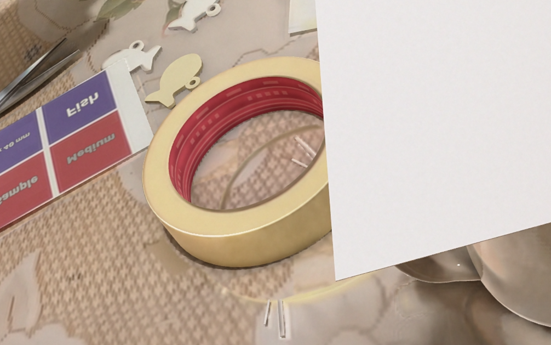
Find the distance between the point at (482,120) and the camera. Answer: around 14.9 cm
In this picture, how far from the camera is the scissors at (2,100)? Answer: around 51.7 cm
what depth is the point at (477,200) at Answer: around 13.9 cm
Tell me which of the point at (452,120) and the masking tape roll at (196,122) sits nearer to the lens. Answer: the point at (452,120)
